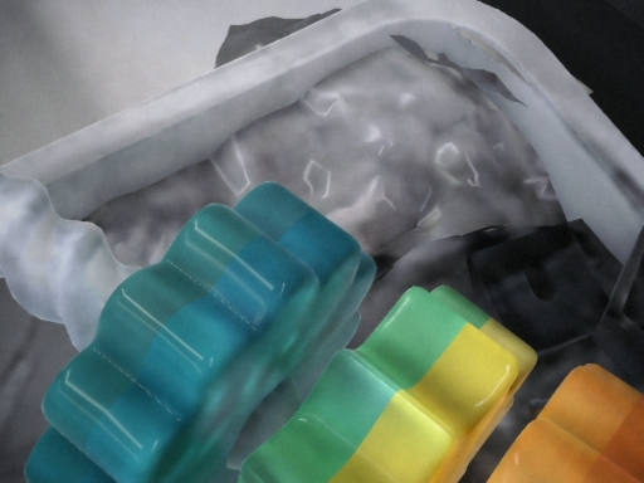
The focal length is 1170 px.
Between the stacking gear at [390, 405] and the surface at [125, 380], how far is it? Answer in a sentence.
The direct distance between the surface at [125, 380] and the stacking gear at [390, 405] works out to 59 millimetres.
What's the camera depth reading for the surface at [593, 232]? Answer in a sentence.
The picture puts the surface at [593, 232] at a depth of 406 millimetres.
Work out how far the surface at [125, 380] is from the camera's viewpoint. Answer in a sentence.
From the viewpoint of this photo, the surface at [125, 380] is 255 millimetres away.
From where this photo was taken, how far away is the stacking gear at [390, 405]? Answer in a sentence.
Looking through the camera, the stacking gear at [390, 405] is about 241 millimetres away.
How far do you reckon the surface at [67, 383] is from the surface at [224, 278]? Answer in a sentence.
A string stretched from the surface at [67, 383] to the surface at [224, 278] would measure 41 millimetres.
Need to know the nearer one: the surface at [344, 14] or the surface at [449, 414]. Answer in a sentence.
In the comparison between the surface at [344, 14] and the surface at [449, 414], the closer to the camera is the surface at [449, 414].
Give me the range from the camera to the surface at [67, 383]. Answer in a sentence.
The surface at [67, 383] lies at roughly 254 millimetres from the camera.
